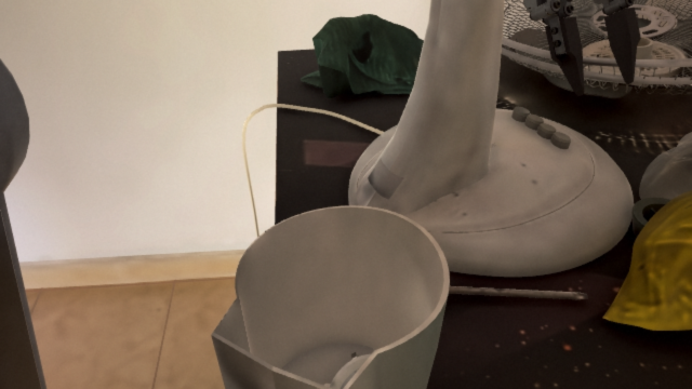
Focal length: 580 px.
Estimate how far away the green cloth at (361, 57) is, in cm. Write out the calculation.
Real span ≈ 8.8 cm
Opposite edges: (359, 16), (363, 92)
Span in pixels = sqrt((363 - 359)^2 + (92 - 16)^2) = 76 px
Depth = focal length * real span / span in pixels = 580 * 8.8 / 76 = 67.2 cm
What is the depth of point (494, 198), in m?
0.447
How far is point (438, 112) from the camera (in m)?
0.424
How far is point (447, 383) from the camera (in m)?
0.363
